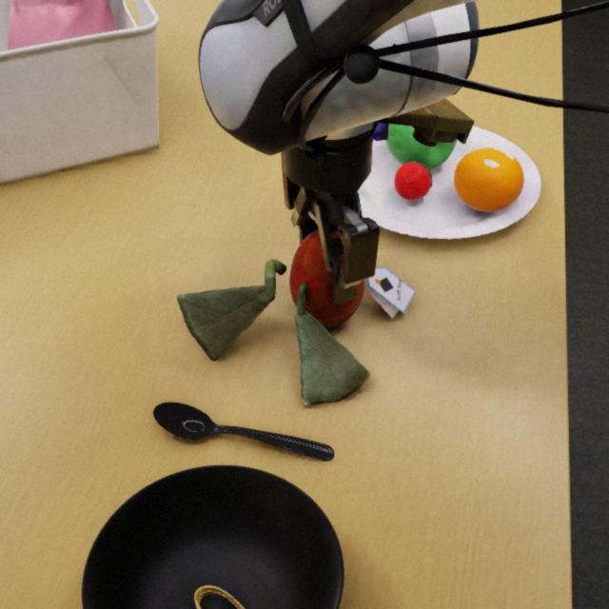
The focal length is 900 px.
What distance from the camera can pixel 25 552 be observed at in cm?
67.0

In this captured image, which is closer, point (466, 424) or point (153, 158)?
point (466, 424)

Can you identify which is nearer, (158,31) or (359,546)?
(359,546)

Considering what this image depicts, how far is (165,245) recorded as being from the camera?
93.3cm

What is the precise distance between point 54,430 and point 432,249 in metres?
0.418

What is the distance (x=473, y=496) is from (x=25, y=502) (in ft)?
1.157

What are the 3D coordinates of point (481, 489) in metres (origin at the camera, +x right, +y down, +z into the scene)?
(0.141, 0.147, 0.713)

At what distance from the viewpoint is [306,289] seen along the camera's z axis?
80.2 centimetres

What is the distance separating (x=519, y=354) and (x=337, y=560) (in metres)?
0.308

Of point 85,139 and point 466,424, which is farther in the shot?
point 85,139

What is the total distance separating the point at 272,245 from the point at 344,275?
198 millimetres

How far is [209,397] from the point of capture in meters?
0.782

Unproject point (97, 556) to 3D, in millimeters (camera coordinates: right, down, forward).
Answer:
(-139, 169, 602)

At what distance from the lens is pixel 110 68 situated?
3.171 ft

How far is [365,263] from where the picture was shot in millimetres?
744

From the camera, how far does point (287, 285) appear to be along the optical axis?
88.8 cm

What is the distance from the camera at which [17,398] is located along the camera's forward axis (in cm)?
78.1
